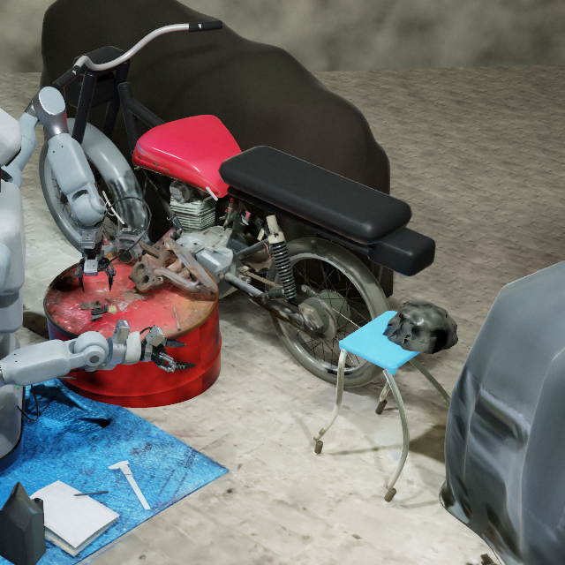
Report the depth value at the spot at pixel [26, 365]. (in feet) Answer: around 10.7 ft
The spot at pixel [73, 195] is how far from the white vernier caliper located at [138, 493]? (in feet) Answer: around 3.0 ft
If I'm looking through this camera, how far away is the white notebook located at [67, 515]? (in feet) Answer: around 11.1 ft
